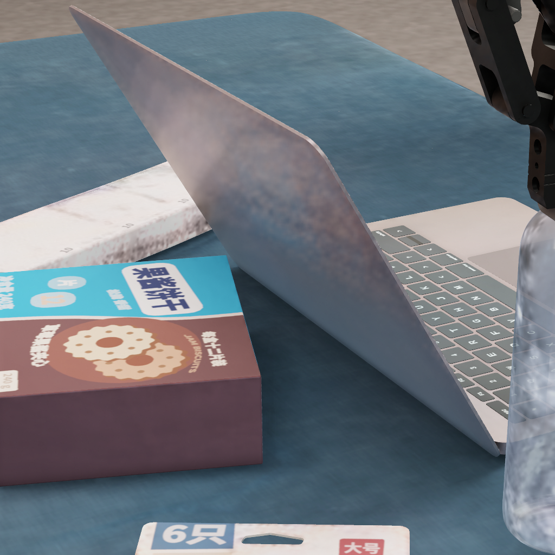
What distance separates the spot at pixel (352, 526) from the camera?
81.8 centimeters
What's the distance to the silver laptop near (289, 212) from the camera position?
88.3 centimeters
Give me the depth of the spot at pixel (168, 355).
88.2 centimeters
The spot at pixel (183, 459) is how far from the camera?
86.9 centimeters
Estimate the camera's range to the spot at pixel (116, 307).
94.0 centimeters
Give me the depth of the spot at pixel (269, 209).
91.7 centimeters
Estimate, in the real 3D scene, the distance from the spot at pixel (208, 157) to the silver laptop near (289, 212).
9.2 centimeters
